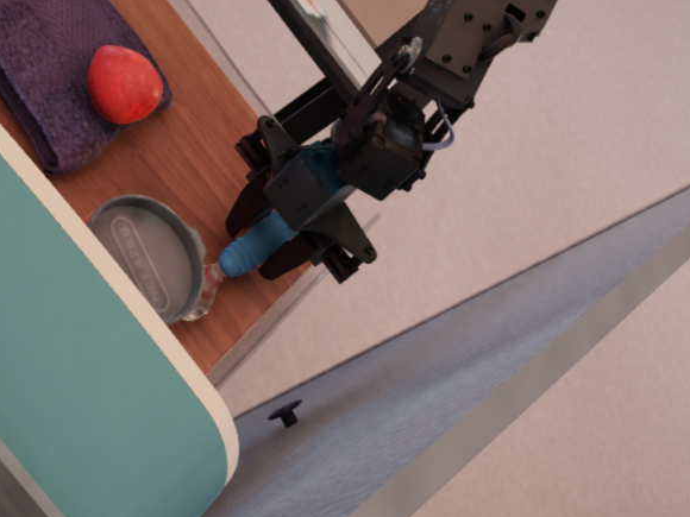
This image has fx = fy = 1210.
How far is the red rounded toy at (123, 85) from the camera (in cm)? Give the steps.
True span ≈ 4.1 cm
Opposite edges: (88, 74), (160, 98)
Span in pixels = √((160 − 88)² + (98 − 74)²) = 76 px
Distance from the camera = focal length × true span ÷ span in pixels = 1210 × 4.1 ÷ 76 = 65.3 cm
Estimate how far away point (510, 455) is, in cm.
192.1
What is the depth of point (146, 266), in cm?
57.2
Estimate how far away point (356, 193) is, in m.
1.95
